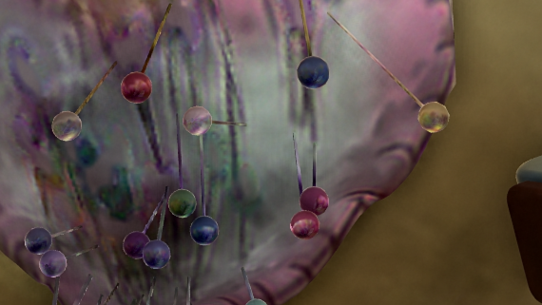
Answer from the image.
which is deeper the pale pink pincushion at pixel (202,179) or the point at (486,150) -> point at (486,150)
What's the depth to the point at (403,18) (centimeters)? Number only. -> 15.5
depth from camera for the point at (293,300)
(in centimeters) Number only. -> 19.9
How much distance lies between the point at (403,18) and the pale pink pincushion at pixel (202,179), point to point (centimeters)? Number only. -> 3.7
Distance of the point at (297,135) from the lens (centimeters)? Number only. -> 16.0
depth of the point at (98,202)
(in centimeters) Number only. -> 16.6
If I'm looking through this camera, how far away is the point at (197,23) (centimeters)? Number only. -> 15.7
